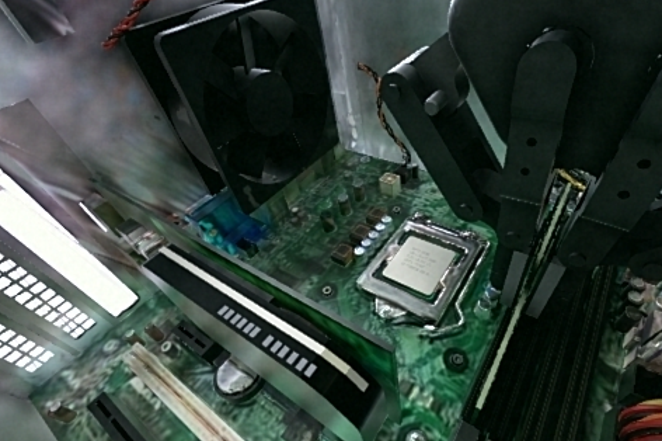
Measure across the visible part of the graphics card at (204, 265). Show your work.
True size ~ 16.1 cm
Edge pixels: (91, 178), (402, 419)
Size in the image = sqrt((402 - 91)**2 + (419 - 178)**2) = 393 px
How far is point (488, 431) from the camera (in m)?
0.120
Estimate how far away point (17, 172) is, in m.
0.128
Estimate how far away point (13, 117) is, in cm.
12.2
